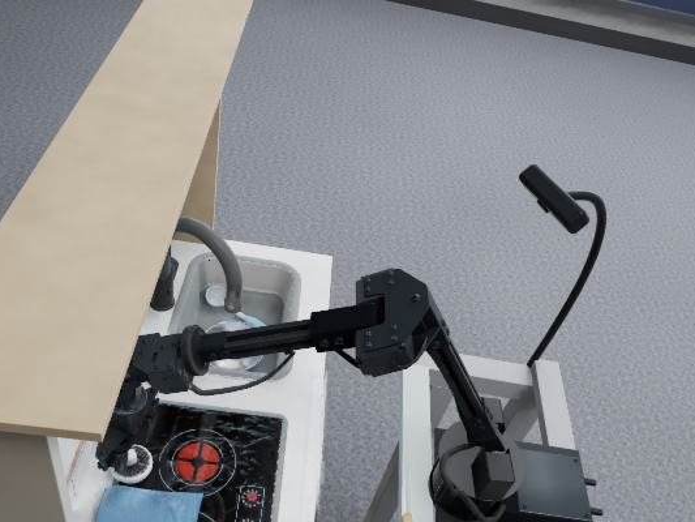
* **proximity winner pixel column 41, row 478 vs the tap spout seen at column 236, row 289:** pixel column 41, row 478
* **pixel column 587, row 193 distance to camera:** 73 cm
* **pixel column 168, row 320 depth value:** 98 cm
